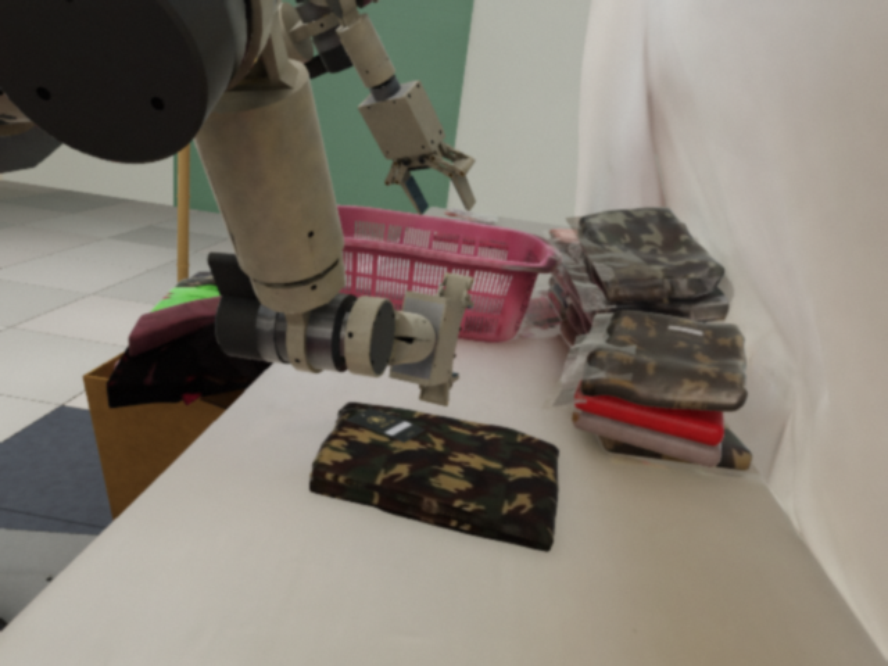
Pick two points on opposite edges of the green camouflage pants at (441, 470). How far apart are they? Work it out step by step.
True size ≈ 27.7 cm
Edges: (320, 444), (557, 496)
Size in the image = √((557 - 320)² + (496 - 444)²) = 243 px
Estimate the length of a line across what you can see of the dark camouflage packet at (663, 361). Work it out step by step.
True size ≈ 21.4 cm
Edges: (578, 350), (744, 372)
Size in the image = √((744 - 578)² + (372 - 350)²) = 167 px
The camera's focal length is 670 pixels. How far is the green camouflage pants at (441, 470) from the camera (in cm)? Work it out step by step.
Distance from the camera = focal length · true size / size in the image = 670 · 27.7 / 243 = 76.4 cm
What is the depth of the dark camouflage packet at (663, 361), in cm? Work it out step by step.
Distance from the camera = focal length · true size / size in the image = 670 · 21.4 / 167 = 85.9 cm
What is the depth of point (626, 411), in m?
0.870
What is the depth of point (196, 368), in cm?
108.3
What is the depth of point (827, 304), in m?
0.594
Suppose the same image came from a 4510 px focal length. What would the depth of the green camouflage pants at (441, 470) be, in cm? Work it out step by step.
Distance from the camera = focal length · true size / size in the image = 4510 · 27.7 / 243 = 514.1 cm
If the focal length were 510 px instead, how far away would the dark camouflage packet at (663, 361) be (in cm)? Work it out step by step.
Distance from the camera = focal length · true size / size in the image = 510 · 21.4 / 167 = 65.4 cm
